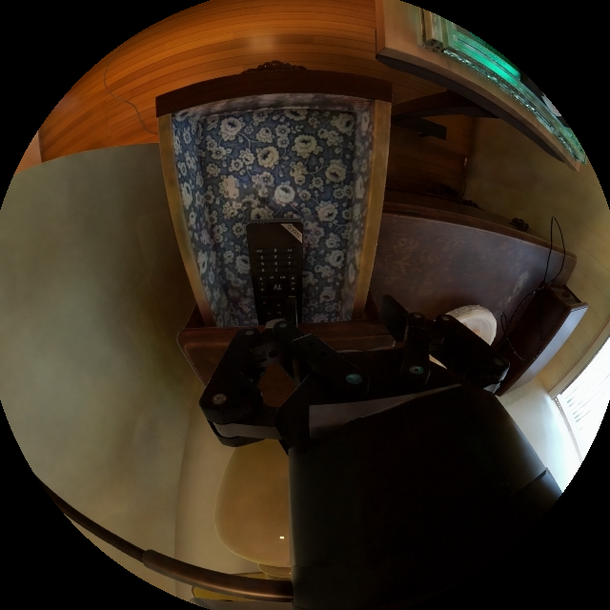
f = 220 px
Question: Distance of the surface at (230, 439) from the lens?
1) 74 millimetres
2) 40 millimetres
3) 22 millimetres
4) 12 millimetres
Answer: 1)

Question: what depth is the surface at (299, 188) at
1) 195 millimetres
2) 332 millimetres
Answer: 1)

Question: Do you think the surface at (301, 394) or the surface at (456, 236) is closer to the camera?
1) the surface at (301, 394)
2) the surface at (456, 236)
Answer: 1)

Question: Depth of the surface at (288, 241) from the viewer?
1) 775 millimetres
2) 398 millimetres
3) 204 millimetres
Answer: 3)

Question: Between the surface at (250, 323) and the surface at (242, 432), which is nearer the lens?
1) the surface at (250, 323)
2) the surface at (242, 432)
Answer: 2)

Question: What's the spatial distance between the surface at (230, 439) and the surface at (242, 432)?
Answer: 8 millimetres.

